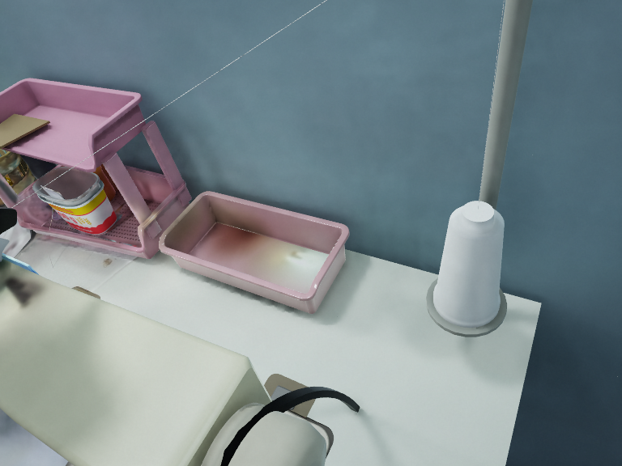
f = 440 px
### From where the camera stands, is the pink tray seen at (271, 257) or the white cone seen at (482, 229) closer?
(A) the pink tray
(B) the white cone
B

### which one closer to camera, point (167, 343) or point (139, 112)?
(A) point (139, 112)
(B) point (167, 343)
B

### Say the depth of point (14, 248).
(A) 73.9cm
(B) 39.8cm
A

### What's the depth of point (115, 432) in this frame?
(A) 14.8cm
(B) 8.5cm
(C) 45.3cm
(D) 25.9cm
D

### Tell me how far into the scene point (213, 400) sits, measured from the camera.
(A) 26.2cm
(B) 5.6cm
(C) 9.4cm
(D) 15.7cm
A

